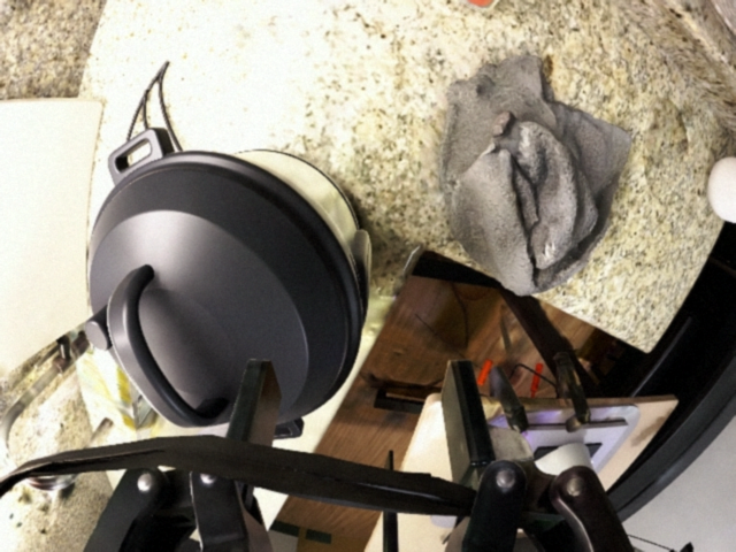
Compared with the spot at pixel (298,271), is the spot at pixel (312,53) closer to the camera?

no

Compared with the spot at pixel (399,147), is the spot at pixel (452,464) closer to the camera?

yes

Compared with the gray towel @ (508,147), is the spot at pixel (691,432) closer to the camera?

no

